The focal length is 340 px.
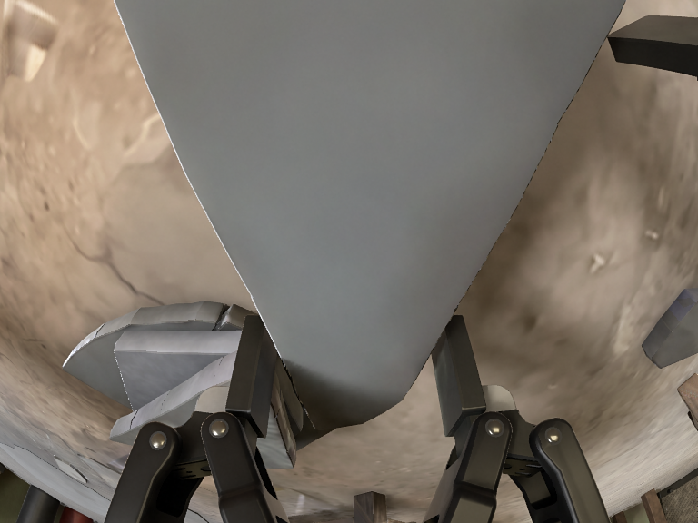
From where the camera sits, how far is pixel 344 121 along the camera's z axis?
0.07 m

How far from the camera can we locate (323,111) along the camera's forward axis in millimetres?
64

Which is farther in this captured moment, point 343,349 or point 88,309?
point 88,309

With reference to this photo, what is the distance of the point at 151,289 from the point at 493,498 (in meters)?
0.23

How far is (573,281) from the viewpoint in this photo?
0.20m

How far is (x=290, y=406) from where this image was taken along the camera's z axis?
0.711 feet

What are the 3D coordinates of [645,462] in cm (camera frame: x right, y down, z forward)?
(80.2, 54.4, 55.6)

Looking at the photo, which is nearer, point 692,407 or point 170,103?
point 170,103

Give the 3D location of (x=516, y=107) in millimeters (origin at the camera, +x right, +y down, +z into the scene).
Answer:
(36, -33, 62)

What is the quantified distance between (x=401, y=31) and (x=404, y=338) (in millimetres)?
83

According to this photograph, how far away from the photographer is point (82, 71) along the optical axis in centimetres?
12.6

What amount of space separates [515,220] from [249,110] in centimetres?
16.4

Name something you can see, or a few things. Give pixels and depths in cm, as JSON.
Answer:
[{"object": "grey slab", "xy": [94, 368], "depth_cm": 23.4}]

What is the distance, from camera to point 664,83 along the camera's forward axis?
0.403 feet

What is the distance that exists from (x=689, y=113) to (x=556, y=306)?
0.17 m

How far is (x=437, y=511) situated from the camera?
7.0 centimetres

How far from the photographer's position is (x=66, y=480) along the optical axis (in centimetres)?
66.2

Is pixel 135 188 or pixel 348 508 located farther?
pixel 348 508
